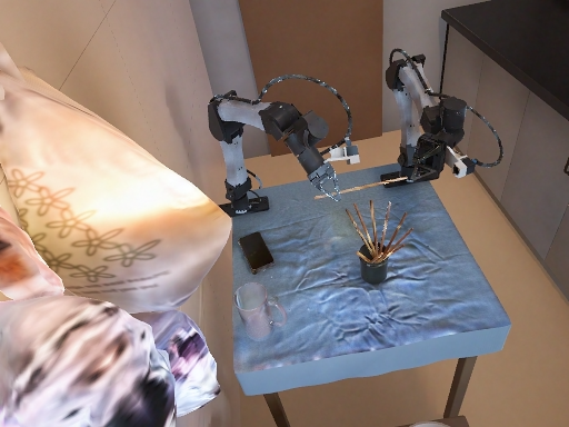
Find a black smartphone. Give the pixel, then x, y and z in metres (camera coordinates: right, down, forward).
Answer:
[261, 254], at (-0.073, 0.130, 1.331)

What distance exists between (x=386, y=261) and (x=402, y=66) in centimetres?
59.0

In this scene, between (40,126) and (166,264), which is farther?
(166,264)

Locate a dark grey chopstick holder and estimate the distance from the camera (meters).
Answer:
[378, 269], 1.147 meters

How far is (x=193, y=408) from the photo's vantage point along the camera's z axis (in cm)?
68.7

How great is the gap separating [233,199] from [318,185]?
457mm

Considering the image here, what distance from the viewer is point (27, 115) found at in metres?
0.476

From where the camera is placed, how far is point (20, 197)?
0.483 metres

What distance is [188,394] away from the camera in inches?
25.76

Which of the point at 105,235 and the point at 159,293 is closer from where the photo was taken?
the point at 105,235

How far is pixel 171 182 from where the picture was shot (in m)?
0.573

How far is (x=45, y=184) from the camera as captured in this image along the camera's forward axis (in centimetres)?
48.7

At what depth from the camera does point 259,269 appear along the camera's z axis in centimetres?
129.0

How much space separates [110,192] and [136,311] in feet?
0.717

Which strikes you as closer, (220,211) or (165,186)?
(165,186)

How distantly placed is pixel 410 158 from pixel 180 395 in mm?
1053

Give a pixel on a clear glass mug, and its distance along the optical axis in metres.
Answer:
(250, 300), 1.126 metres

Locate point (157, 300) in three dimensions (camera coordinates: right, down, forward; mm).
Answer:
(-185, 127, 603)

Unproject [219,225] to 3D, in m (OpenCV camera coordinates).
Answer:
(-0.097, 0.017, 0.616)

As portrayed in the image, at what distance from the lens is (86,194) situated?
506mm
